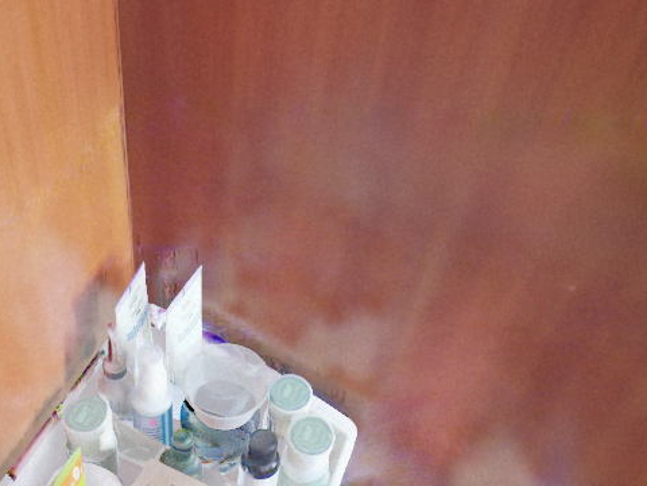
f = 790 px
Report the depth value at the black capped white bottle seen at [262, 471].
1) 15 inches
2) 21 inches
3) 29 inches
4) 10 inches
2
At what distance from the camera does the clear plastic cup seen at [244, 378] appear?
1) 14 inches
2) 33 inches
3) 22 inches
3
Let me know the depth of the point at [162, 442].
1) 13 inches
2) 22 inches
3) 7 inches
2
